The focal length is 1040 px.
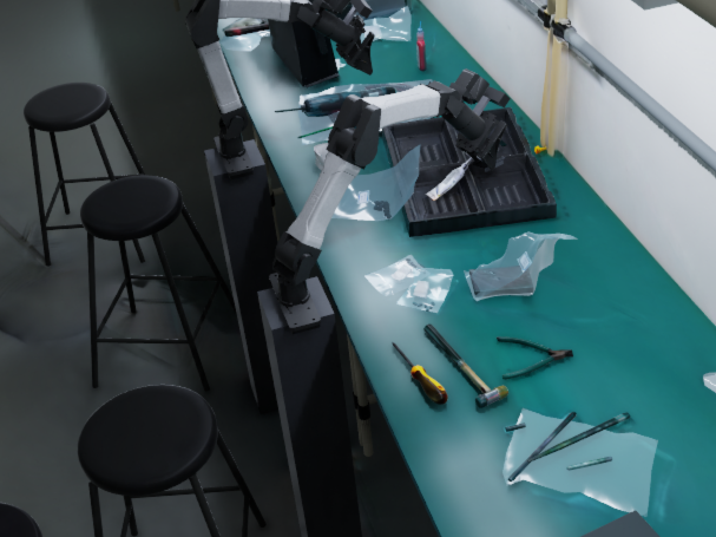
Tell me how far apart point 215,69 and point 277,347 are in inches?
30.73

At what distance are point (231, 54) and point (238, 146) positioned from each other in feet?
2.126

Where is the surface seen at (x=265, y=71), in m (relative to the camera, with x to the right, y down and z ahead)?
(-0.281, -0.601, 3.168)

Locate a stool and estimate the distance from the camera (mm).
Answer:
(140, 208), 3148 mm

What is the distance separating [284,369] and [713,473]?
92.7 cm

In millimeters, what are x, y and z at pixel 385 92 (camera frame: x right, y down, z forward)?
(76, -491, 2900)

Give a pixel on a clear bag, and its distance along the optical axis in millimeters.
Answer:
(624, 479), 1797 millimeters

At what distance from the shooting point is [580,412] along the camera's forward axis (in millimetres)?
1946

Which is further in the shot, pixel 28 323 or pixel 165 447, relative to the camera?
pixel 28 323

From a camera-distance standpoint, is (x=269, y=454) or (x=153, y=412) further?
(x=269, y=454)

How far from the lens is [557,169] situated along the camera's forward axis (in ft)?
8.559

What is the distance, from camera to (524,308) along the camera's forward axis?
219.5 centimetres

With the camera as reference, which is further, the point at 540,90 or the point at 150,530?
the point at 150,530

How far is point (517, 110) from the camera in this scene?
2.858 metres

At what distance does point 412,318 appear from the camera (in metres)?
2.201

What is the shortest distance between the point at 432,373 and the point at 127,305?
77.26 inches

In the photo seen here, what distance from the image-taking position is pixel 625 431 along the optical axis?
190.0 centimetres

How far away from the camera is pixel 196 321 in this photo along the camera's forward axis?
11.987ft

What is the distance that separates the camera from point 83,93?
3790mm
